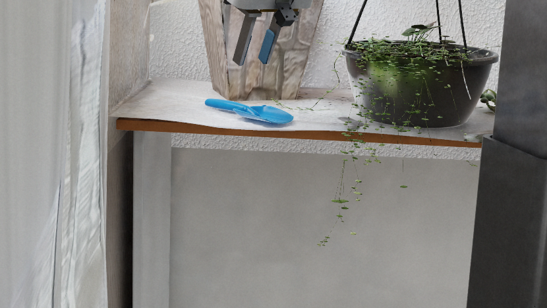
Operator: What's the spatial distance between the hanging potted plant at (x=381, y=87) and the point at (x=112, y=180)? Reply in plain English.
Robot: The direct distance between the hanging potted plant at (x=381, y=87) and the point at (x=112, y=180) works out to 0.46 metres.
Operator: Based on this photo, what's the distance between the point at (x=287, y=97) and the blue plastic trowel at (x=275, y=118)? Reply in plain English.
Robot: Measured in 3D, the distance from the point at (x=287, y=97) to the blue plastic trowel at (x=275, y=118) is 0.20 metres.
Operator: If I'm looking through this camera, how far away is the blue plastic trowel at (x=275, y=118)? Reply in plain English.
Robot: The distance from the camera to the blue plastic trowel at (x=275, y=118) is 1.46 metres.
